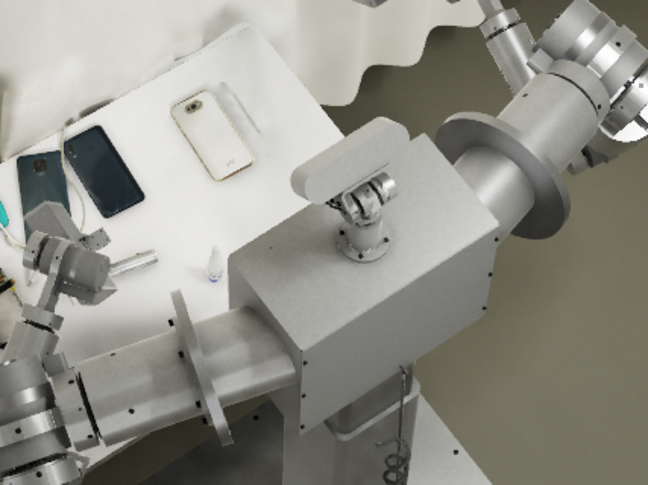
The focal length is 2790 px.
- depth reading for the black phone at pixel (97, 165): 4.6 metres.
- range the white phone at pixel (208, 140) to the black phone at pixel (97, 165): 0.2 metres.
- the spot at pixel (630, 367)/the spot at pixel (431, 168) farther from lens: The spot at pixel (630, 367).
- real distance the silver metal tube at pixel (143, 259) to the spot at pixel (506, 153): 0.9 metres.
- camera range to the spot at pixel (506, 153): 3.8 metres.
